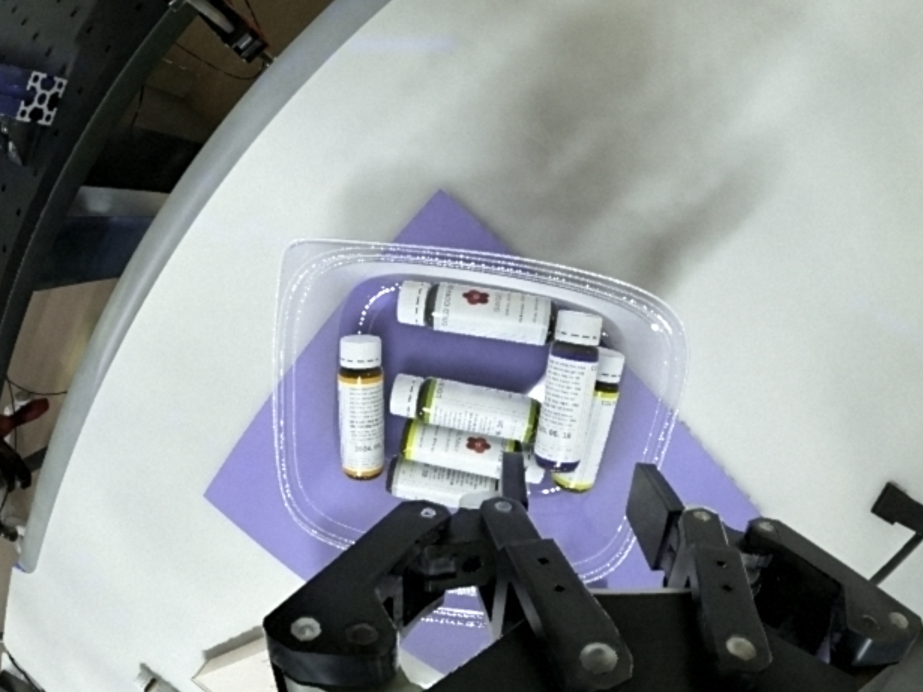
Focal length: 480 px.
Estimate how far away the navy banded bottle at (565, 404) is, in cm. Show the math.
Actual size ≈ 6.3 cm
Opposite edges: (554, 472), (576, 344)
Apparent size = sqrt((576 - 554)^2 + (472 - 344)^2) = 130 px
Distance = focal length * actual size / apparent size = 480 * 6.3 / 130 = 23.3 cm
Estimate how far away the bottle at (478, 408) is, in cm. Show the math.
Actual size ≈ 2.4 cm
Opposite edges: (474, 432), (482, 387)
Apparent size = sqrt((482 - 474)^2 + (432 - 387)^2) = 46 px
Distance = focal length * actual size / apparent size = 480 * 2.4 / 46 = 25.0 cm
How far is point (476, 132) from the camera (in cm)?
22.9
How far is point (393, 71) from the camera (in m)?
0.220
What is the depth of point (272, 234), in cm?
24.8
